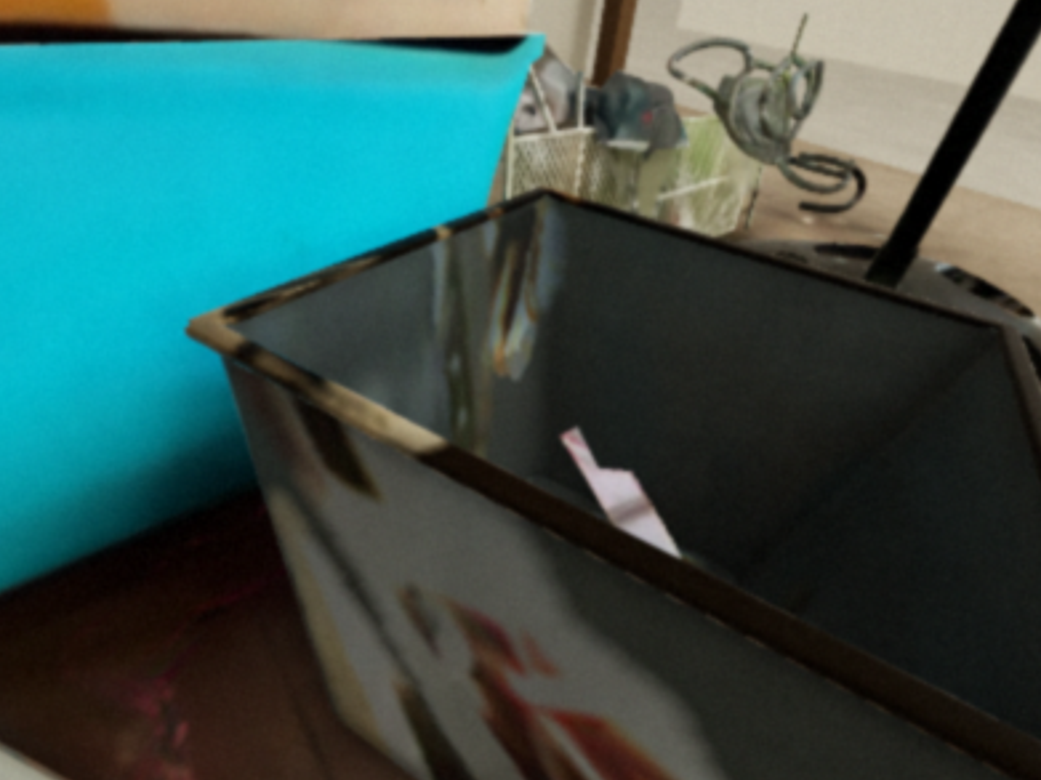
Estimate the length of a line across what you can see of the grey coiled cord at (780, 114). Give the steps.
Physical span: about 10.0 cm
Endpoints: (741, 151), (822, 76)
Span in the image = sqrt((822 - 741)^2 + (151 - 76)^2) = 110 px
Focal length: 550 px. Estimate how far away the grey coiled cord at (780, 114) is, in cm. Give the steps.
Depth = focal length * physical span / span in the image = 550 * 10.0 / 110 = 50.0 cm
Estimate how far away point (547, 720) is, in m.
0.210
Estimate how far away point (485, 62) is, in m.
0.325
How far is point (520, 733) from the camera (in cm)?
22.0
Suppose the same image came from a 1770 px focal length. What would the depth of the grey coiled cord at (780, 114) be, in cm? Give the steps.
Depth = focal length * physical span / span in the image = 1770 * 10.0 / 110 = 160.9 cm
